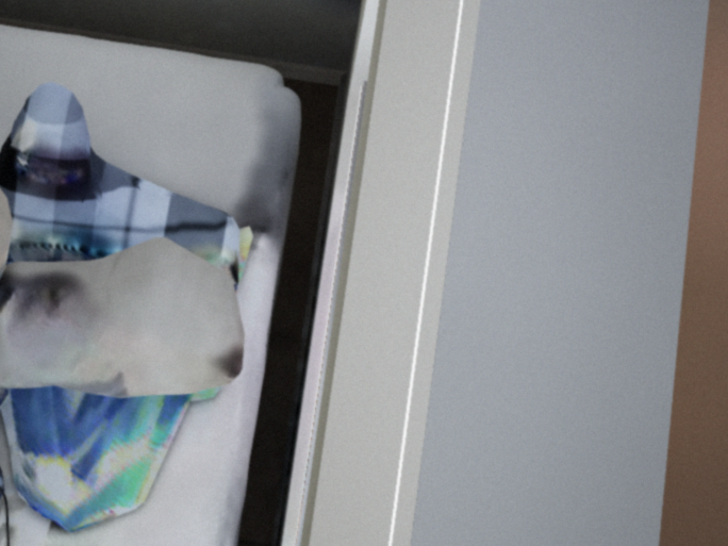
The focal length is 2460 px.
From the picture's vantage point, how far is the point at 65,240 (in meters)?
4.520

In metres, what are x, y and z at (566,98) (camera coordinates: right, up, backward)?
(0.268, 0.230, -3.252)

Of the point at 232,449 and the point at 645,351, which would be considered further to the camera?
the point at 232,449

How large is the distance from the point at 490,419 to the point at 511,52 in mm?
509

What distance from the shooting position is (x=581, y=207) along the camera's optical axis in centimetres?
320.1

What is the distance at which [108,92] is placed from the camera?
4.737m

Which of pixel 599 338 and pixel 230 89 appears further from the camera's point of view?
pixel 230 89

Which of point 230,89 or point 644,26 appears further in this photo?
point 230,89

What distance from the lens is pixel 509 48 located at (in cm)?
326.9

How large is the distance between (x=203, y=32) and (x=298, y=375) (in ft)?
2.560

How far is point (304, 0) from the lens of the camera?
16.830ft

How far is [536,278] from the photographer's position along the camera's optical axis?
10.375ft

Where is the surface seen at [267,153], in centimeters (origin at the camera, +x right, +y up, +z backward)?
(-18.4, 22.8, -472.1)

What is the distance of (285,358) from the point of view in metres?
5.253

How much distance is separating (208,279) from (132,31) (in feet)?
3.798

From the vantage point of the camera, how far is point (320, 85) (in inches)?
215.54

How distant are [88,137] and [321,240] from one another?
921 mm

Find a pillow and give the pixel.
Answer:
(116,336)
